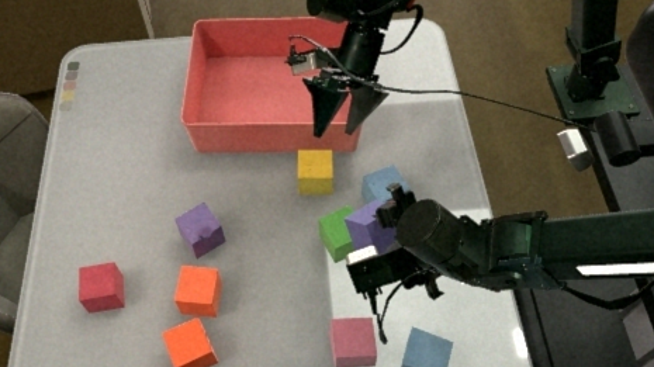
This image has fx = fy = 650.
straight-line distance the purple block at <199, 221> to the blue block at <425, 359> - 414 millimeters.
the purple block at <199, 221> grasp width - 65 millimeters.
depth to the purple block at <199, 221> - 1076 millimeters.
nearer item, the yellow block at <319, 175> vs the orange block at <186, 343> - The orange block.
